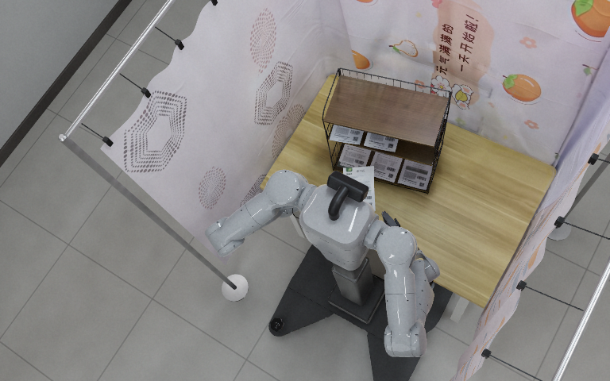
> How far does the camera sit from the rack @ (x=349, y=106)? Measure in feet. Number only.
6.9
> Identify whichever of the spot at (x=155, y=250) and the spot at (x=328, y=199) lies farther from the camera.
spot at (x=155, y=250)
> Find the distance between the spot at (x=295, y=379) and the spot at (x=560, y=235). Measure in feet. Number only.
4.8
> For this image, is the camera closer to the spot at (x=409, y=335) or not, when compared with the spot at (x=328, y=379)?
yes
> How far away does the spot at (x=560, y=235) sit from the point where this was shot? Measure in feet. Number only.
9.8
